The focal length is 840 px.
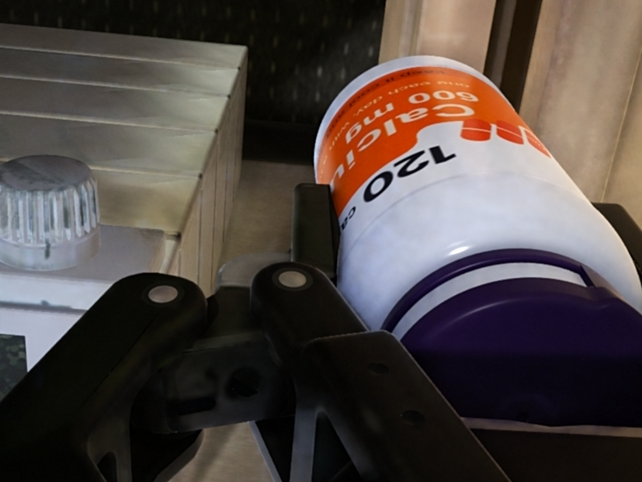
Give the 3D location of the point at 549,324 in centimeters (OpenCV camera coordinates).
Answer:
(2.9, 1.1, 10.9)

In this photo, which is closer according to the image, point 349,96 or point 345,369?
point 345,369

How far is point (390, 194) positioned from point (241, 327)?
0.033 m

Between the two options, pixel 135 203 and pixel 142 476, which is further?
pixel 135 203

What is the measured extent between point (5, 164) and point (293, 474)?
0.846 ft

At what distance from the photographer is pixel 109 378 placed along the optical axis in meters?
0.100

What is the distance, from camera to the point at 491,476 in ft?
0.269

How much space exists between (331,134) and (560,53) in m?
0.054

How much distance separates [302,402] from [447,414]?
0.073ft

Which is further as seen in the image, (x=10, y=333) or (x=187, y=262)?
(x=187, y=262)

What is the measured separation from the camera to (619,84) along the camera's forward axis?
7.48 inches

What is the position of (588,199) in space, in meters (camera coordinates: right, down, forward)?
(0.064, -0.010, 0.203)

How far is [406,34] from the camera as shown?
259 mm

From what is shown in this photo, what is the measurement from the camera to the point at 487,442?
3.83 inches

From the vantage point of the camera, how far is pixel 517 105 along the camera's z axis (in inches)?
13.29

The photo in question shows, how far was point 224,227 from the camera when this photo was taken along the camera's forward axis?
0.642 metres

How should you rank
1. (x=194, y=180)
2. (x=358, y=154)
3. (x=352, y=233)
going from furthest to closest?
(x=194, y=180), (x=358, y=154), (x=352, y=233)

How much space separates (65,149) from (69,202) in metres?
0.164

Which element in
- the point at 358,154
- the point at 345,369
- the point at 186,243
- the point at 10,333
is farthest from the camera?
the point at 186,243

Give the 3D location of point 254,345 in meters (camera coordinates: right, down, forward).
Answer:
(-0.010, 0.015, 0.120)

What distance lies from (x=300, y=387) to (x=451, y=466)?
28mm

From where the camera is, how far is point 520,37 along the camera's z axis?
1.068 feet

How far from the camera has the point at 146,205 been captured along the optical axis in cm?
41.7
